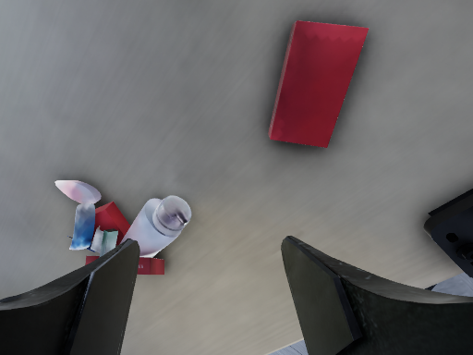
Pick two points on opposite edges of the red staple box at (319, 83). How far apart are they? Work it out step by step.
Real size ≈ 4.1 cm
Endpoints: (280, 75), (347, 89)
Apparent size = sqrt((347 - 280)^2 + (89 - 75)^2) = 68 px
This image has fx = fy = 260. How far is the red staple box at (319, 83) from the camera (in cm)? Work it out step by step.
Distance = focal length * real size / apparent size = 260 * 4.1 / 68 = 15.7 cm
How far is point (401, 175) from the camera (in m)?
0.20
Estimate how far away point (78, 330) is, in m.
0.08
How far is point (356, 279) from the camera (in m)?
0.08
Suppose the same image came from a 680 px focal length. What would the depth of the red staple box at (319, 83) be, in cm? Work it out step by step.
Distance = focal length * real size / apparent size = 680 * 4.1 / 68 = 41.0 cm
